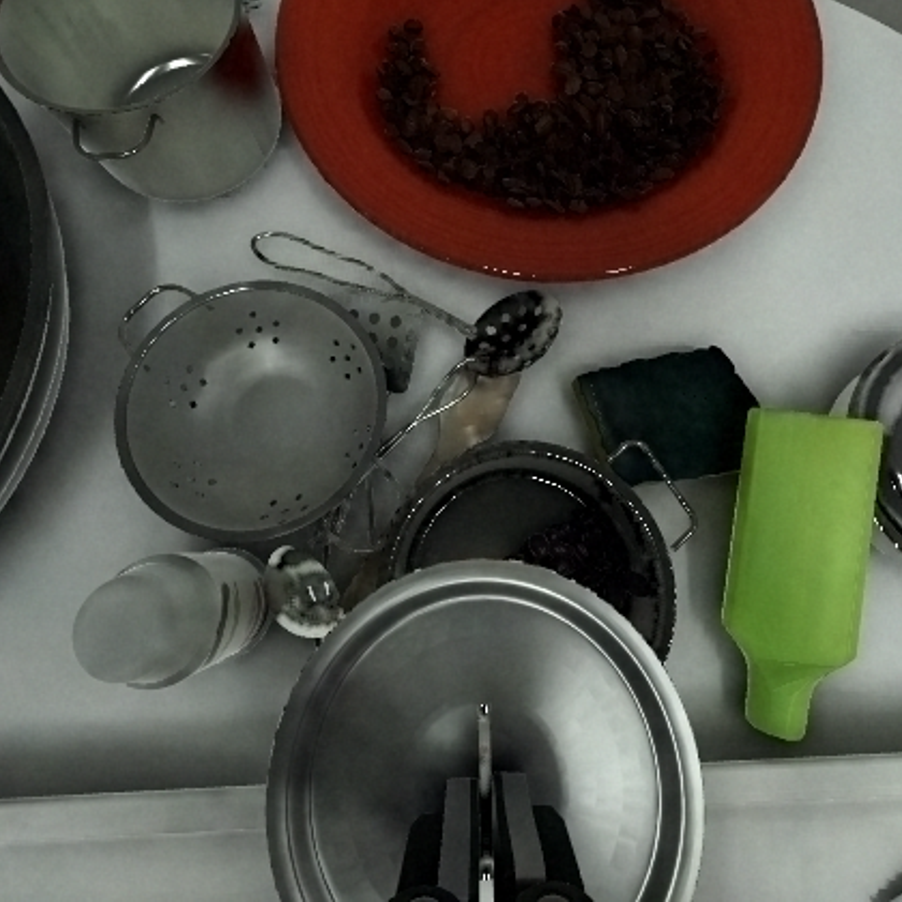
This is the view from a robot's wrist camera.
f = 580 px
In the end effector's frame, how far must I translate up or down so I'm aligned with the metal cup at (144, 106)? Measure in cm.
20.5 centimeters up
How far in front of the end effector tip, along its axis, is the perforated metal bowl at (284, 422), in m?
0.101 meters
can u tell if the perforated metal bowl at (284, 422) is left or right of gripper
left
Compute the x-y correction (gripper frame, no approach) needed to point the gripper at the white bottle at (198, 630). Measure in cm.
8.5 centimeters left, then 2.7 centimeters up
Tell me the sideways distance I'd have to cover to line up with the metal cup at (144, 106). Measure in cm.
12.1 centimeters left
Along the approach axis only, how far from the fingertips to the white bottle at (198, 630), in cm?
4.4 centimeters
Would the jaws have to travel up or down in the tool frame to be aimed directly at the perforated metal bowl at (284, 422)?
up
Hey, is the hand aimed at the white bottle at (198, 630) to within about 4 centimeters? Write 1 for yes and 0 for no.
0
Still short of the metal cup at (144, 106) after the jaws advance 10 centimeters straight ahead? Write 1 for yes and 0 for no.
0
